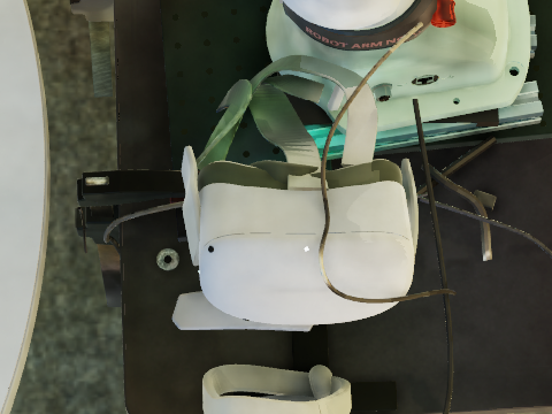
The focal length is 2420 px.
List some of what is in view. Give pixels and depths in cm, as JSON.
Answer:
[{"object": "cord", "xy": [115, 222], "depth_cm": 202.6}, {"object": "headset", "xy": [237, 214], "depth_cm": 181.7}]

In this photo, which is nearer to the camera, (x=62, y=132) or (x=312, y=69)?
(x=312, y=69)

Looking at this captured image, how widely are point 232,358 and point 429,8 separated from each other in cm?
33.8

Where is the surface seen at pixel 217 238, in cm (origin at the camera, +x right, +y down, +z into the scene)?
(-4.3, 2.4, 180.5)

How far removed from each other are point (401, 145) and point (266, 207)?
26.8 centimetres

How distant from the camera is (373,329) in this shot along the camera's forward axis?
2.02m

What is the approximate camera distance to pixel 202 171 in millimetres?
1879

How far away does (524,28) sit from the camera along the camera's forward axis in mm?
2053

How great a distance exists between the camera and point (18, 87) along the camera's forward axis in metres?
2.14

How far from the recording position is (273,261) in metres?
1.80

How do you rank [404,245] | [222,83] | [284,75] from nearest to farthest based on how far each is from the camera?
1. [404,245]
2. [284,75]
3. [222,83]

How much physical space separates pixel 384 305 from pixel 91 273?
1.04 meters

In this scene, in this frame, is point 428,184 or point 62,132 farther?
point 62,132

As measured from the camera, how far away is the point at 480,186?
206.3 centimetres

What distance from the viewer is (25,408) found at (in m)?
2.78

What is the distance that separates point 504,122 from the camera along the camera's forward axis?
6.762ft

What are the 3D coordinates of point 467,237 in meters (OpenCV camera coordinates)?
(0.162, 0.026, 2.049)

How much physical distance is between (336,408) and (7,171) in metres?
0.40
